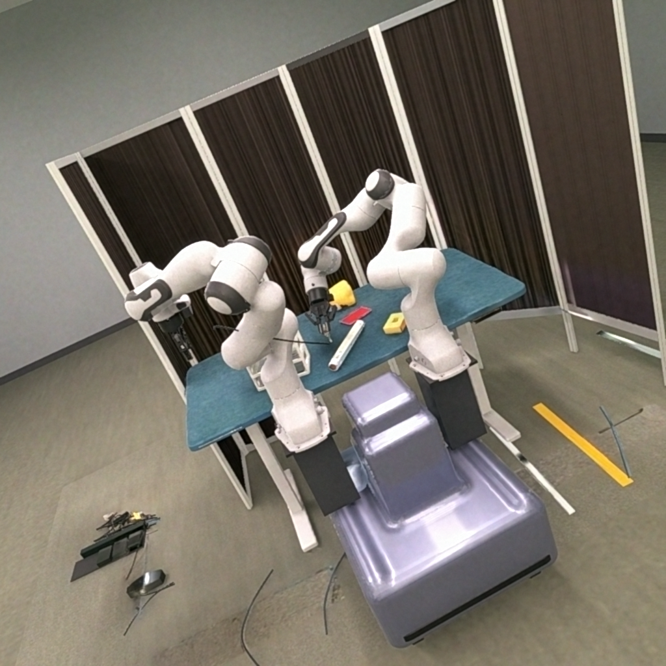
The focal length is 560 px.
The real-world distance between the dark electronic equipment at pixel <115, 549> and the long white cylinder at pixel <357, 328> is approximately 1.70 metres.
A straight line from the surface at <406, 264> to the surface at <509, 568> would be 0.98 metres long.
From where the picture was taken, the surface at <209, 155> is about 2.57 metres away.
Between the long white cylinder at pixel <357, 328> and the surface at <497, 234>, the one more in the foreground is the long white cylinder at pixel <357, 328>.
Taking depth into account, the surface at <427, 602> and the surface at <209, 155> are 2.03 metres apart.
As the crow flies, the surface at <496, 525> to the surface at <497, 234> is 1.47 metres.
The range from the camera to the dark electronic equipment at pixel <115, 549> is 2.80 metres.
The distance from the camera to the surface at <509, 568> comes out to 1.72 metres.
